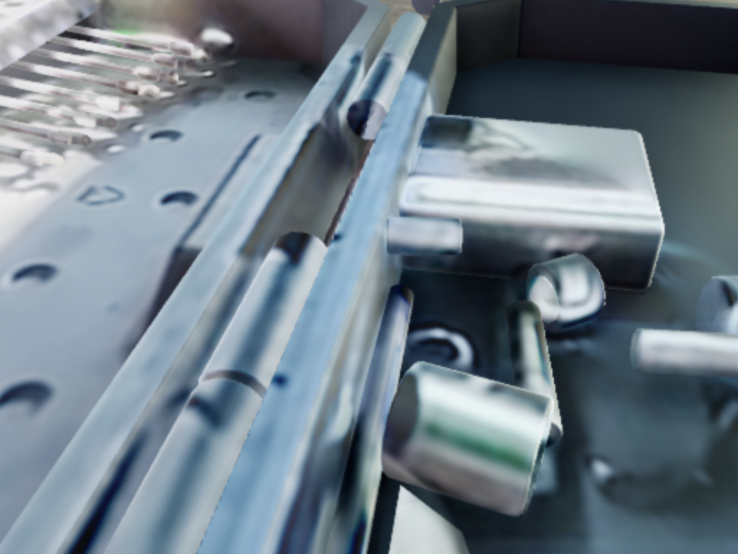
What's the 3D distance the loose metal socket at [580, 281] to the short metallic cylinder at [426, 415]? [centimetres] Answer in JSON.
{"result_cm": 6.9}

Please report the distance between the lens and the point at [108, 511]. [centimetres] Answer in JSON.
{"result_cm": 12.6}

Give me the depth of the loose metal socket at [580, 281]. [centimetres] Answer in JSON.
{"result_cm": 18.7}

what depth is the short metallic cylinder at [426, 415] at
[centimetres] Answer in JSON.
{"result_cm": 14.1}

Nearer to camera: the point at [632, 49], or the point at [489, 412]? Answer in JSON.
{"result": "point at [489, 412]"}

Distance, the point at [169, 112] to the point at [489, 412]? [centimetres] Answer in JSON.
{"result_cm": 26.3}

